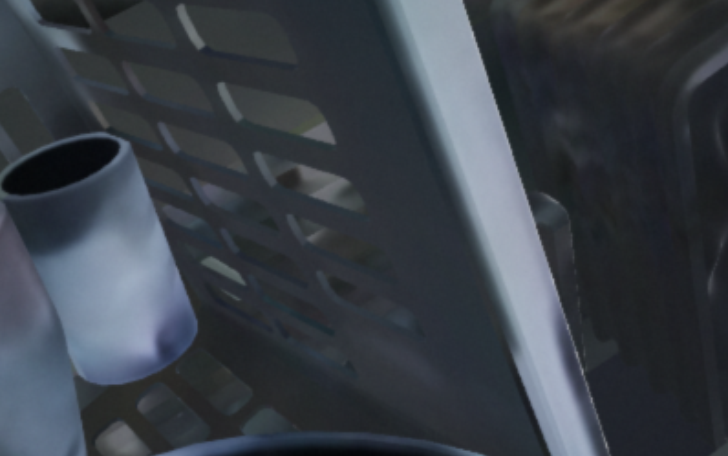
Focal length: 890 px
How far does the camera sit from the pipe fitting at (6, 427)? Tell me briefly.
That's 25.0 cm.
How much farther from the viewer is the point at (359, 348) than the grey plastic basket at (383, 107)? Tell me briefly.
About 9.0 cm further away.
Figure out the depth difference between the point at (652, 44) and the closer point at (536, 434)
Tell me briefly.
It's 35.1 cm farther away.
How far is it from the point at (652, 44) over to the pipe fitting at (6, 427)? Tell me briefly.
About 44.4 cm, straight-line.
